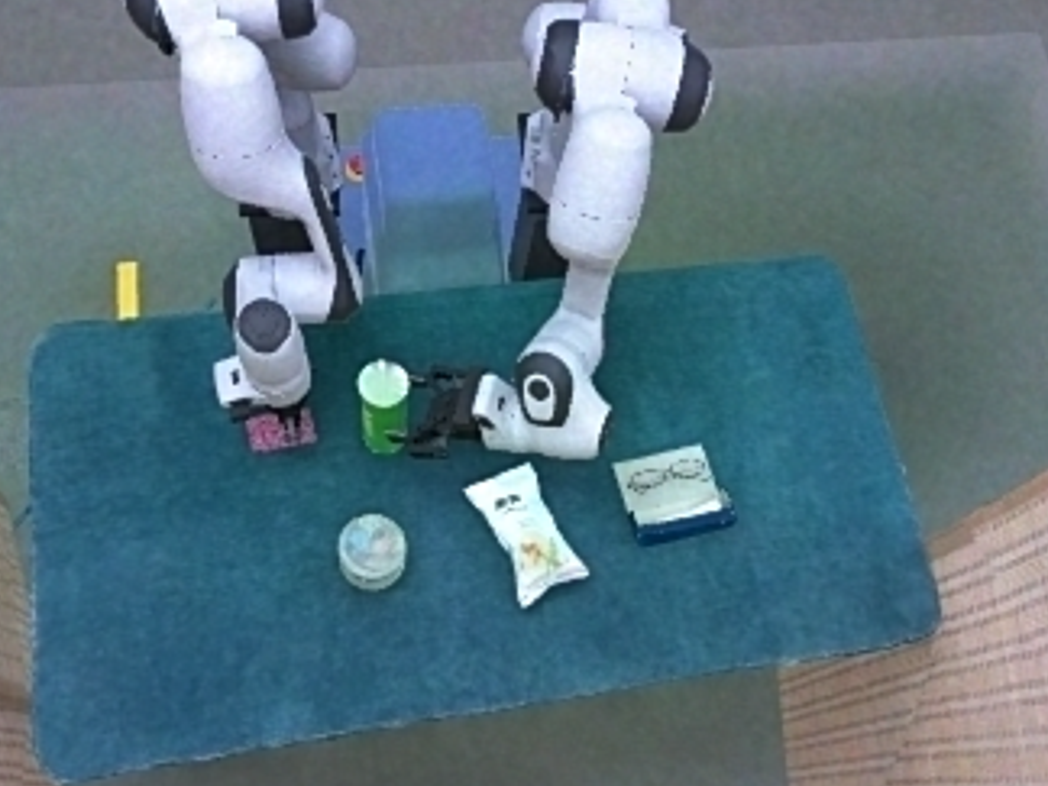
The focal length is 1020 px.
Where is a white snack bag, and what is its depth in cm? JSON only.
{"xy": [535, 532], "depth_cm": 157.4}
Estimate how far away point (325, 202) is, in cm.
127.2
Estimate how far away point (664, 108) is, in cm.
120.9
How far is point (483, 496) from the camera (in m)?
1.60
